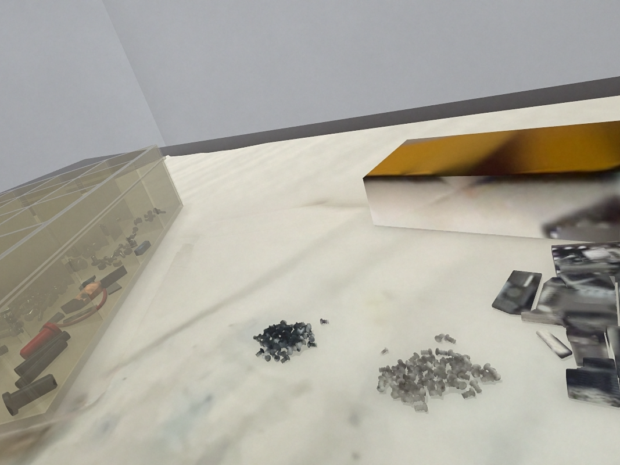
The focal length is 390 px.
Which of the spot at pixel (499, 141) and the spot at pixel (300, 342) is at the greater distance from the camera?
spot at pixel (499, 141)
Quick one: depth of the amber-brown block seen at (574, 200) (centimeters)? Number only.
14.6
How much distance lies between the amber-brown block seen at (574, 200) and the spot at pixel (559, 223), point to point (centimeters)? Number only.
1.1
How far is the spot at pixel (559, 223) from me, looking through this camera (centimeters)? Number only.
15.3
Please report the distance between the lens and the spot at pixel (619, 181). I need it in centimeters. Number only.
13.5
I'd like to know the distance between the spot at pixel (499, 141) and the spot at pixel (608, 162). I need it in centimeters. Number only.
5.5
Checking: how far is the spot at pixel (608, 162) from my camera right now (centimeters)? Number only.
14.3
